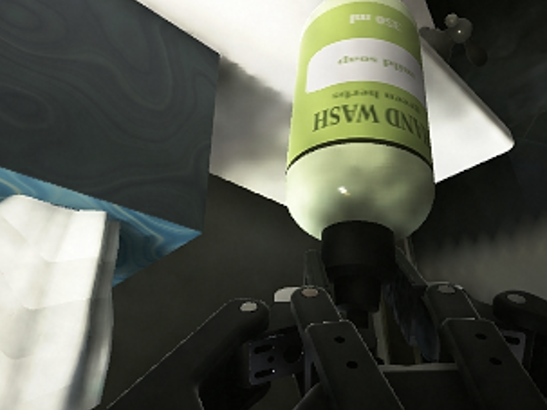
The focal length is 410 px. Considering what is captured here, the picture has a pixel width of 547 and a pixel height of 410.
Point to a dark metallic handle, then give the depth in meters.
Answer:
[455, 24], 0.348 meters

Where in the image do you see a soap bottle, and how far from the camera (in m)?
(360, 100), 0.156 m

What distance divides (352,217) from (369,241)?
1.1 cm

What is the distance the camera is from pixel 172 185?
200 mm

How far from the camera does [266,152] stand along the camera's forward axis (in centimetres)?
36.1

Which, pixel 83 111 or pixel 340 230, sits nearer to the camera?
pixel 340 230

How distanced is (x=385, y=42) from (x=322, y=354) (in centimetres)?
13.7

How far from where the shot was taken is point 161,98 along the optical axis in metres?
0.216

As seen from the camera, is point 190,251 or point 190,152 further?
point 190,251

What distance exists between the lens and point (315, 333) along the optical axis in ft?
0.319

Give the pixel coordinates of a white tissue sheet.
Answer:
(9, 327)

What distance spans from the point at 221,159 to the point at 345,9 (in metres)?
0.209

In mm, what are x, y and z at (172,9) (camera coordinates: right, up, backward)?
(-59, 115, -238)

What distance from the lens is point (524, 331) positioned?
11.3 cm

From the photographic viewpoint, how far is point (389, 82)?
0.528 feet

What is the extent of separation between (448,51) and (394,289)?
0.973 feet

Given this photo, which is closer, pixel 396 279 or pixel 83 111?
pixel 396 279

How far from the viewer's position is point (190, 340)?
0.341ft

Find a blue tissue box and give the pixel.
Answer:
(58, 76)

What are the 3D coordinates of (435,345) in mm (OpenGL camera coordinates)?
(50, -42, -123)

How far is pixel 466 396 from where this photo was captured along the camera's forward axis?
3.35 inches
